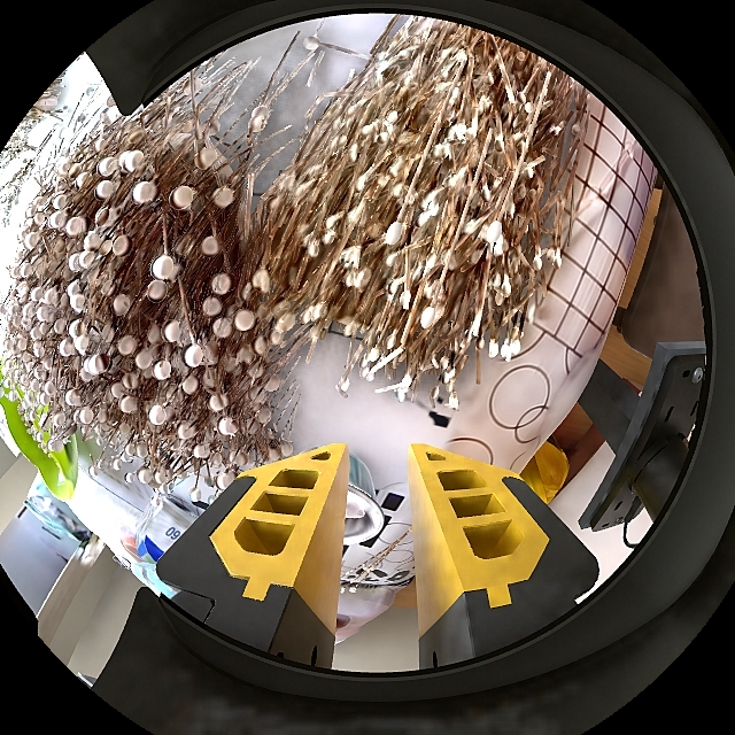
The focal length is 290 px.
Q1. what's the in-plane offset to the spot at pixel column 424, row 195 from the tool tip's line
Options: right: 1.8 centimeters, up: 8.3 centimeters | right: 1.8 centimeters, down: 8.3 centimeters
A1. right: 1.8 centimeters, up: 8.3 centimeters

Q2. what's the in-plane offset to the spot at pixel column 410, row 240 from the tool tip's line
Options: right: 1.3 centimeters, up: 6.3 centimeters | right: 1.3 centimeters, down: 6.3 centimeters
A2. right: 1.3 centimeters, up: 6.3 centimeters

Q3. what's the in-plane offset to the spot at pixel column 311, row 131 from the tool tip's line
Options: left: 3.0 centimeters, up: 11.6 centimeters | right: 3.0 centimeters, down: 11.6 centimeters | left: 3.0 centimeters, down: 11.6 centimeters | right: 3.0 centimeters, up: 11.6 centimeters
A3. left: 3.0 centimeters, up: 11.6 centimeters

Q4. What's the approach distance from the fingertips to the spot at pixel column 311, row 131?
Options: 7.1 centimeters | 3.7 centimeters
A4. 7.1 centimeters

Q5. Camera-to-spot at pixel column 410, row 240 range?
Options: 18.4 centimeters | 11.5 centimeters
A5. 11.5 centimeters

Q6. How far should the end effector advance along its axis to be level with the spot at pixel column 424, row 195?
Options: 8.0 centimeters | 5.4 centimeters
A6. 5.4 centimeters

